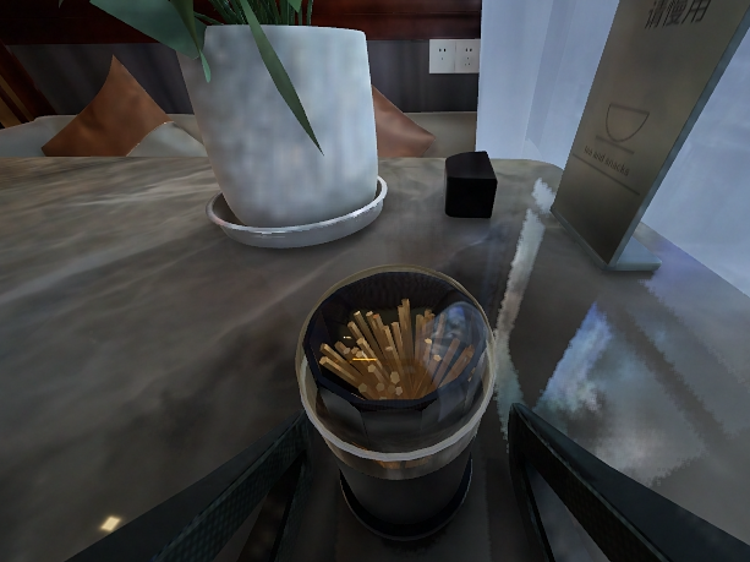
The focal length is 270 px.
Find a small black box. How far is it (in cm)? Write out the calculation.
Position in the image: (464, 176)
Edges: (444, 183), (496, 185)
Span in the image = sqrt((496 - 444)^2 + (185 - 183)^2) = 52 px
Real span: about 4.7 cm
Depth = focal length * real span / span in the image = 270 * 4.7 / 52 = 24.4 cm
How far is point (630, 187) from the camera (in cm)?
16.3
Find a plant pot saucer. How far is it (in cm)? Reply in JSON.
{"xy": [228, 219], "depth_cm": 24.8}
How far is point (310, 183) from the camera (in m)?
0.20
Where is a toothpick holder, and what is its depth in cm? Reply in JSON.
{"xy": [406, 519], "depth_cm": 7.8}
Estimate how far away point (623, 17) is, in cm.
16.8
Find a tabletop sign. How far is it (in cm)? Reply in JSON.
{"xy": [635, 67], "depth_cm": 15.9}
